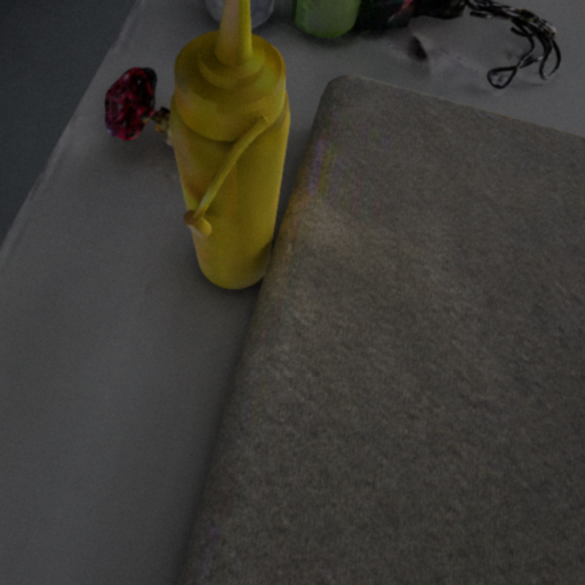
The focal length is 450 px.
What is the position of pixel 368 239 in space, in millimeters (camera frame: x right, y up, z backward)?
(42, 30, -251)

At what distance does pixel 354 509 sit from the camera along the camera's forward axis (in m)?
0.198

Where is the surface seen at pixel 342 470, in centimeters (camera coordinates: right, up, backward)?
(2.2, -8.0, -20.4)

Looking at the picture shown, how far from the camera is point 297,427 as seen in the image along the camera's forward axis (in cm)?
20.8

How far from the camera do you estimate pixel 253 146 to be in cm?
16.7

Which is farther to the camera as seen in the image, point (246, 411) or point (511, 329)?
point (511, 329)

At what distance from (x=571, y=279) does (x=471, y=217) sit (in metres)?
0.065

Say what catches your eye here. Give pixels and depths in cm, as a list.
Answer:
- tangled black electronics (443, 13): 40.0 cm
- valve (133, 107): 29.4 cm

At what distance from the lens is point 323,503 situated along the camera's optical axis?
197mm

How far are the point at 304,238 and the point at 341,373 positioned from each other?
2.99 inches

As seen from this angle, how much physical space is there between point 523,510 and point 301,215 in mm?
180

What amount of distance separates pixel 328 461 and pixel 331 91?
224mm

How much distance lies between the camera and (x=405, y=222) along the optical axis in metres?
0.259

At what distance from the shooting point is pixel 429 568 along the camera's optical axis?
0.631ft

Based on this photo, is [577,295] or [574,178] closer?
[577,295]

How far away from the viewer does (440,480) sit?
0.207m

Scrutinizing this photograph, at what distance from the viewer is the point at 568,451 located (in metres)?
0.219

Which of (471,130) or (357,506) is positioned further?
(471,130)
